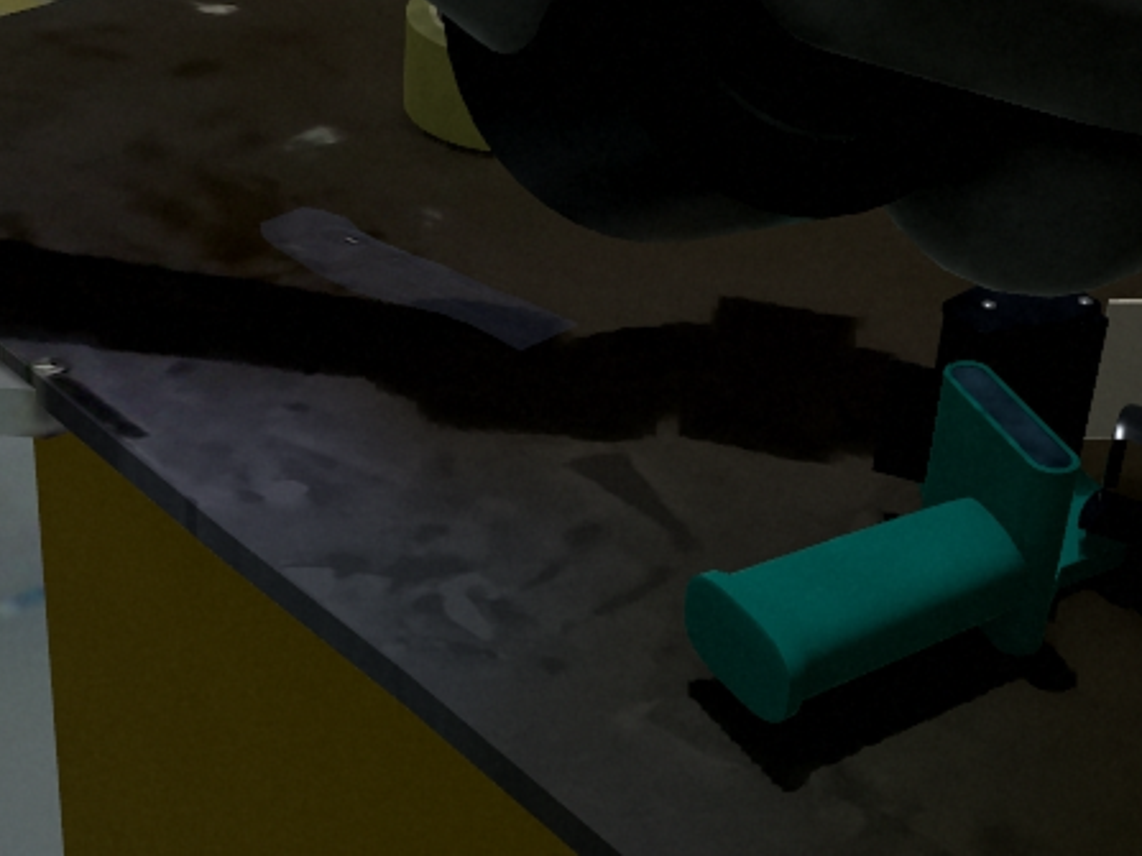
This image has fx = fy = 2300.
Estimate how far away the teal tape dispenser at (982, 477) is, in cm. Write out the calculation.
Physical span ≈ 12.4 cm
Edges: (949, 299), (1017, 656)
Span in pixels = sqrt((1017 - 949)^2 + (656 - 299)^2) = 363 px
Distance = focal length * physical span / span in pixels = 2300 * 12.4 / 363 = 78.6 cm
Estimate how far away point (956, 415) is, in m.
0.75
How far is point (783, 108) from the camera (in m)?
0.38
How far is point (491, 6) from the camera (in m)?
0.39
